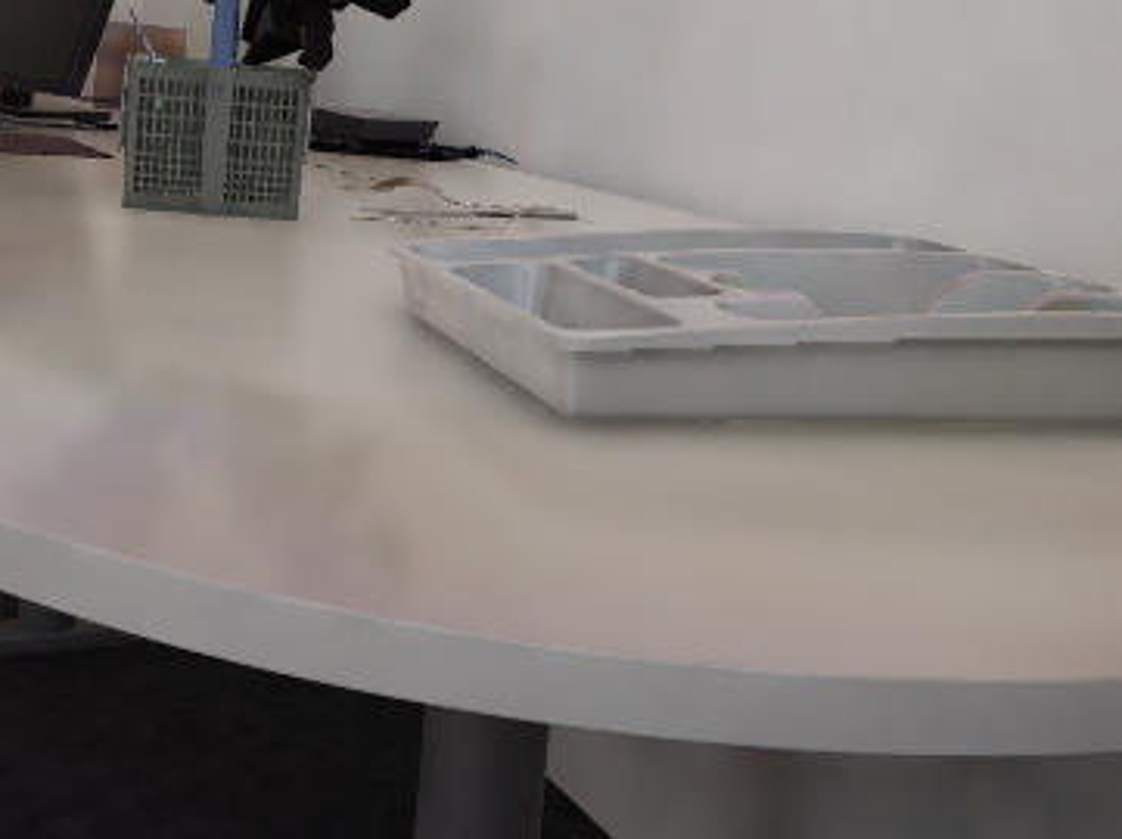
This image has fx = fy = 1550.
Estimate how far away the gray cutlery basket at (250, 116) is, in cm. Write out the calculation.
Real size: about 15.6 cm
Opposite edges: (124, 72), (313, 91)
Size in the image = sqrt((313 - 124)^2 + (91 - 72)^2) = 190 px
Depth = focal length * real size / size in the image = 1550 * 15.6 / 190 = 127.3 cm
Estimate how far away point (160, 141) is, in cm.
129.0
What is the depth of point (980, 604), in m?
0.468
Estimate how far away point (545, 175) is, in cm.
200.8
